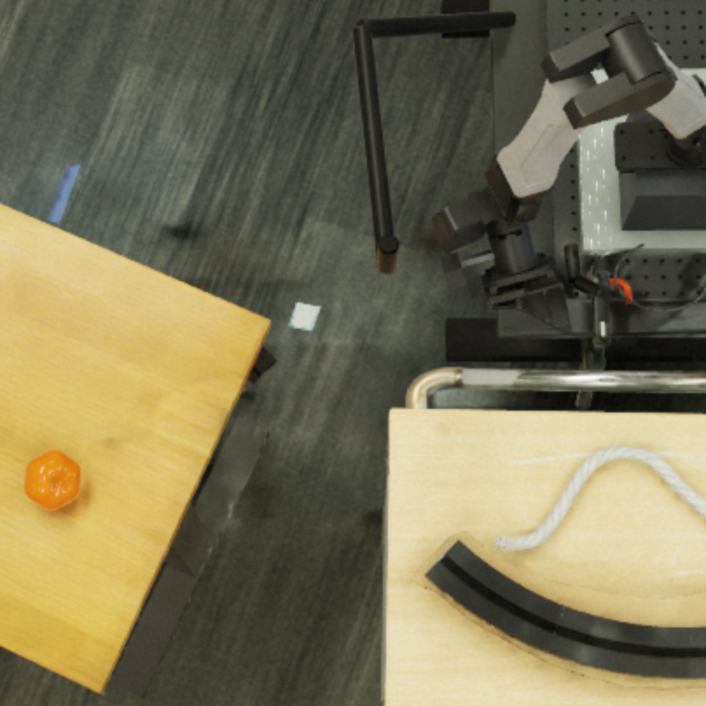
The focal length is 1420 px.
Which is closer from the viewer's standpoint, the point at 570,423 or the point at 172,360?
the point at 570,423

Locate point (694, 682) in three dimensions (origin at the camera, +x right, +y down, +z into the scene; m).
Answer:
(0.427, 0.412, 1.775)

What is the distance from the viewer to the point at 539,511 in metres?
1.897

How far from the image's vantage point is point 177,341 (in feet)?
7.070

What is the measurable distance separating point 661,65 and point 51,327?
99.8 centimetres

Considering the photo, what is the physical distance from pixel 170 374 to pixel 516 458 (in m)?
0.553

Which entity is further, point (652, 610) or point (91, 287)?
point (91, 287)

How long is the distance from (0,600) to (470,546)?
70.5 centimetres

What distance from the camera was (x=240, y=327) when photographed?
216.1cm

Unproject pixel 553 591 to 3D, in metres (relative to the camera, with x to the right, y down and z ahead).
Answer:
(0.256, 0.305, 1.815)

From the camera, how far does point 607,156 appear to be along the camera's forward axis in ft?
7.087

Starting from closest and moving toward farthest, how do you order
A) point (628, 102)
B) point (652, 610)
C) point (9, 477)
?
point (628, 102), point (652, 610), point (9, 477)

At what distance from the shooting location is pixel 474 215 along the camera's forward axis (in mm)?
1890

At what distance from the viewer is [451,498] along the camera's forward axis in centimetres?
190.3

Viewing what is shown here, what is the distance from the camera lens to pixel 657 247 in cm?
211.8

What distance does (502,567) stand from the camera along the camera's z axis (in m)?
1.827

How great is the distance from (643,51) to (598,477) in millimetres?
569

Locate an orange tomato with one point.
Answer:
(49, 469)
